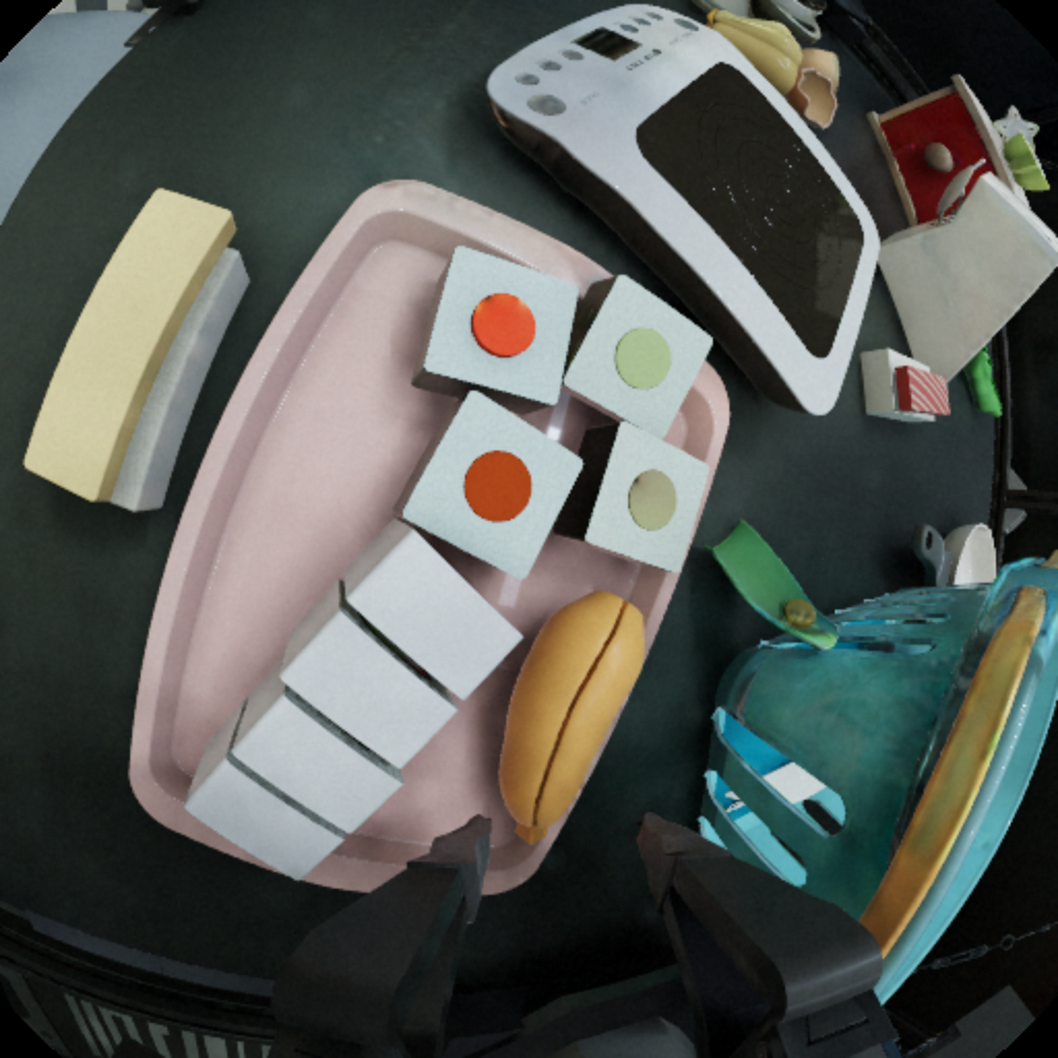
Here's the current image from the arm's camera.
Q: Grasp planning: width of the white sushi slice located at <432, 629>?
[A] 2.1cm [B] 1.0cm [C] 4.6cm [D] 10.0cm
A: [A] 2.1cm
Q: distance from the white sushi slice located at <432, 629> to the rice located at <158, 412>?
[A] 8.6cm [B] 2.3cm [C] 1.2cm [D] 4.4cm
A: [A] 8.6cm
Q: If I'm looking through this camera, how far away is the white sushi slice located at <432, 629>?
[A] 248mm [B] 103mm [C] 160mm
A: [B] 103mm
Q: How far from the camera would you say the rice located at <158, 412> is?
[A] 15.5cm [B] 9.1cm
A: [B] 9.1cm
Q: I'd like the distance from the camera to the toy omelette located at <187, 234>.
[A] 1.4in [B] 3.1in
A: [B] 3.1in
